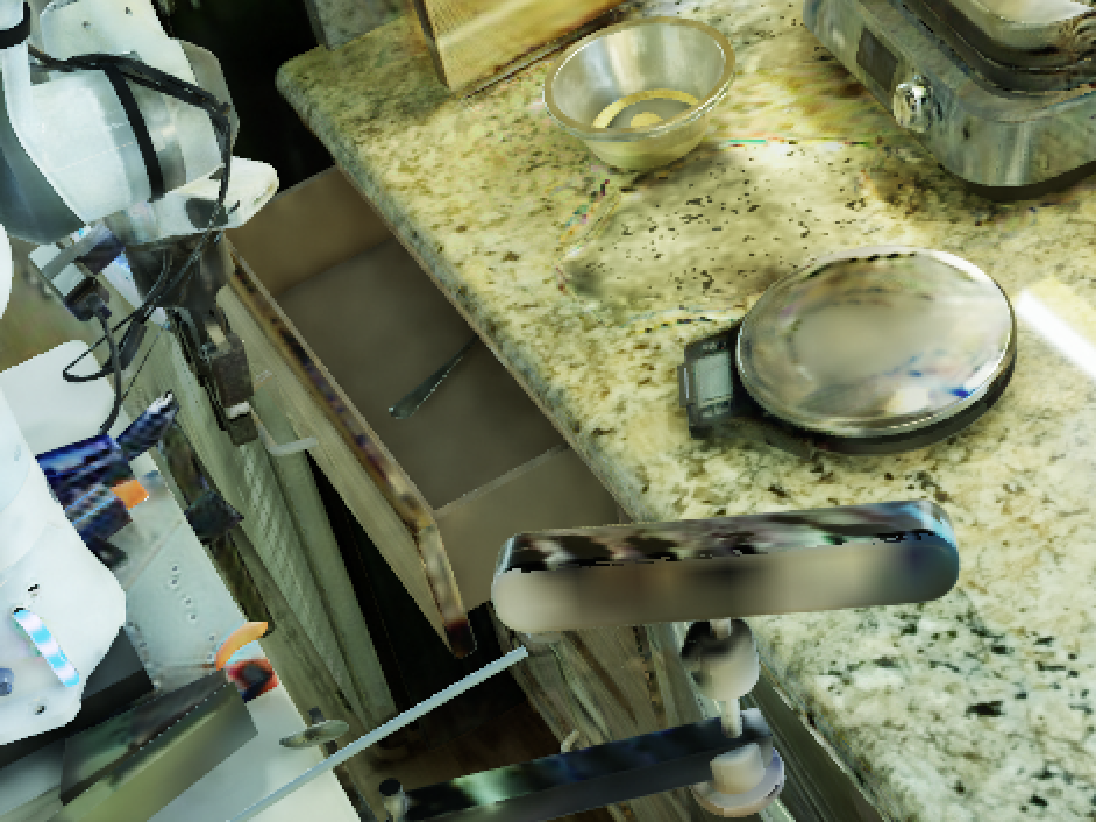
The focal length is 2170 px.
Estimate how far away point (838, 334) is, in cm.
136.4
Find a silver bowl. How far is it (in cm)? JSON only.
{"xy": [606, 68], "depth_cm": 162.0}
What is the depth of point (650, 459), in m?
1.379
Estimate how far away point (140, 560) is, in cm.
149.7
